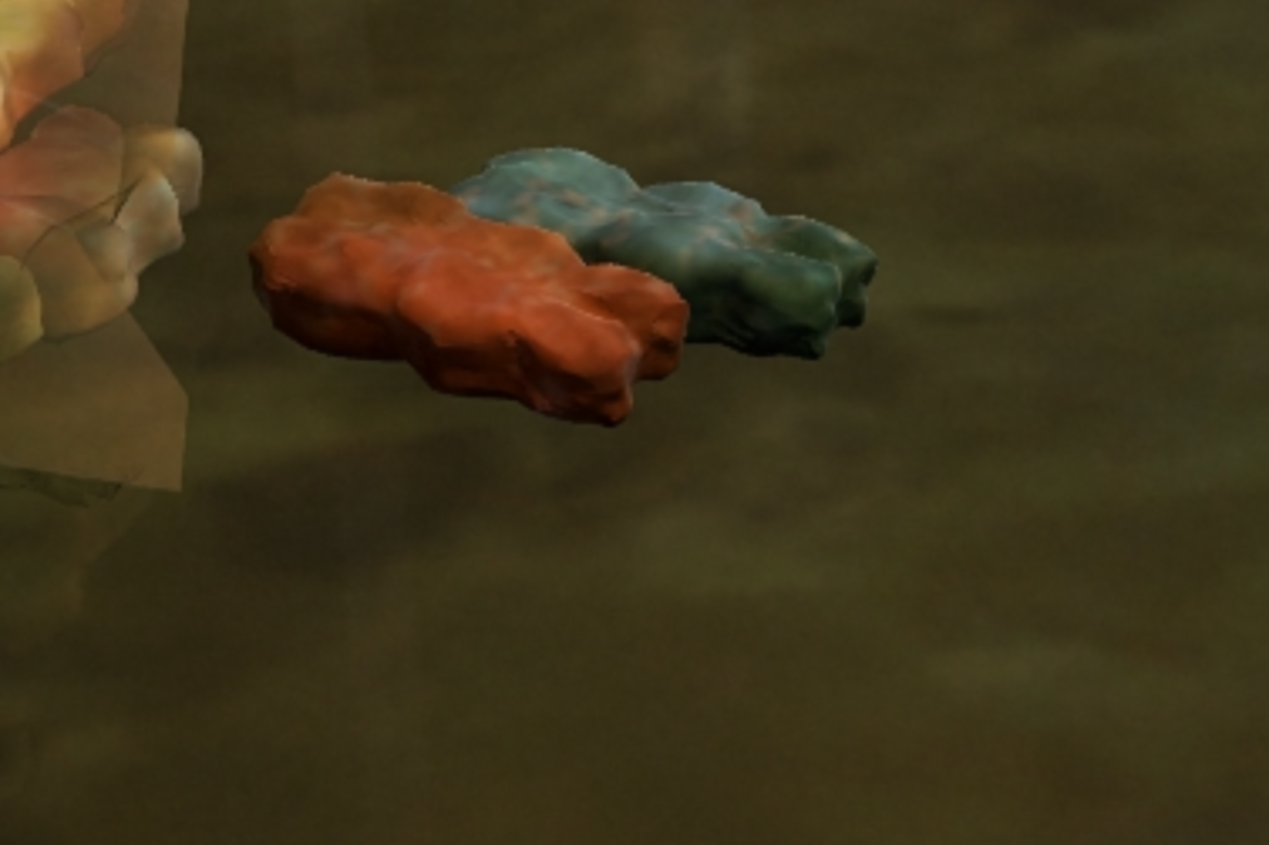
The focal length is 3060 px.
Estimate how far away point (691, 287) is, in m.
0.210
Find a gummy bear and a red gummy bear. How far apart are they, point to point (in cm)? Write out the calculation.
Gummy bear: at (759, 264), depth ≈ 20.9 cm
Red gummy bear: at (425, 301), depth ≈ 20.4 cm
Difference in the image plane ≈ 2.2 cm
Depth difference = 20.9 − 20.4 = 0.5 cm
Total distance = √(difference in the image plane² + depth difference²) = √(2.2² + 0.5²) = 2.3 cm
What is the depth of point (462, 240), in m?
0.210
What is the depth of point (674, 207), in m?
0.216
